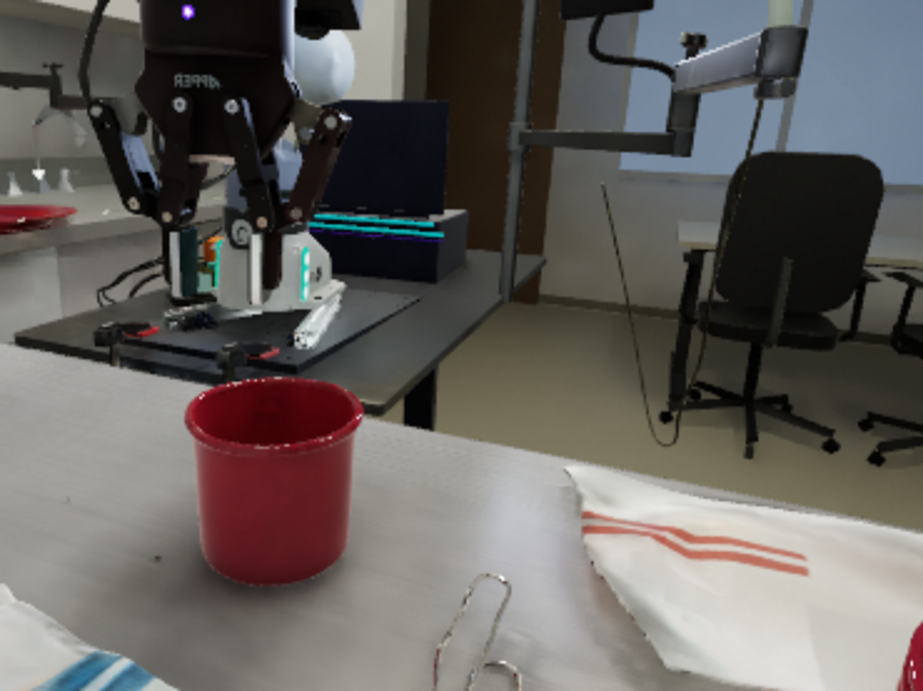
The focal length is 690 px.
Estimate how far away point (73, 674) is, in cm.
22.6
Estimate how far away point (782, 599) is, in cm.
33.4
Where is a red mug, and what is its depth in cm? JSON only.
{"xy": [293, 435], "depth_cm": 40.5}
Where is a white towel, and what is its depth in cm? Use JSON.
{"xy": [762, 570], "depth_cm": 35.1}
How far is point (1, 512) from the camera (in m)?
0.400
